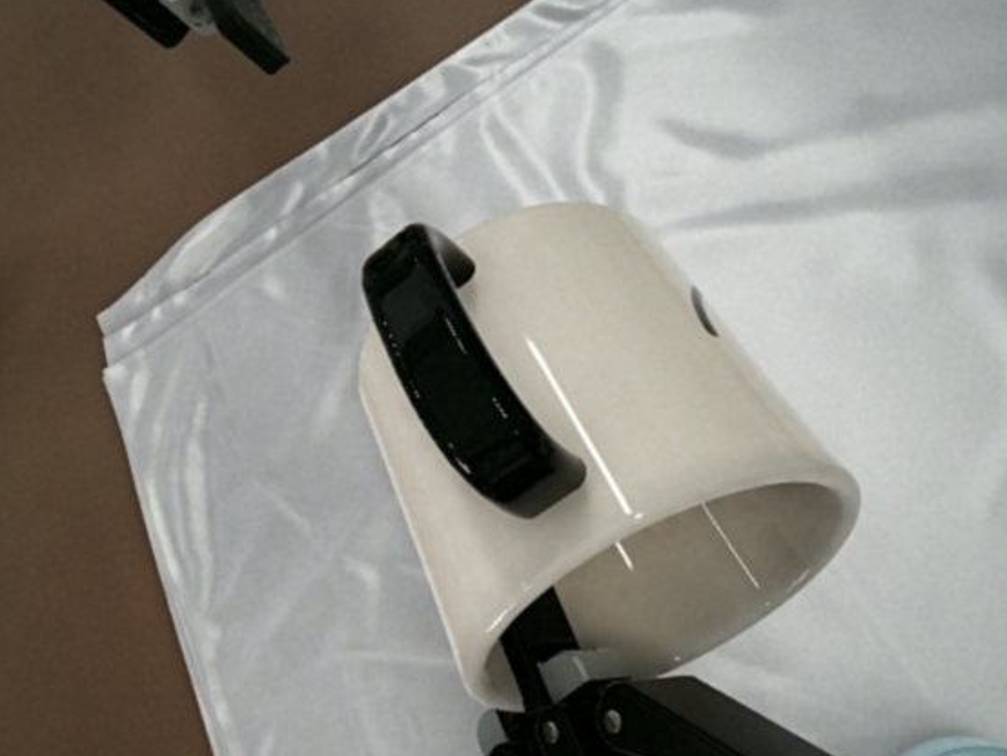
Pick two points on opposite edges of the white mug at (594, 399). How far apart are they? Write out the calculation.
Physical size ≈ 12.3 cm
Edges: (525, 207), (689, 662)
Size in pixels = √((689 - 525)² + (662 - 207)²) = 484 px
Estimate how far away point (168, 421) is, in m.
0.645
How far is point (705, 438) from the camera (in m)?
0.183
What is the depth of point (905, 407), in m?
0.470
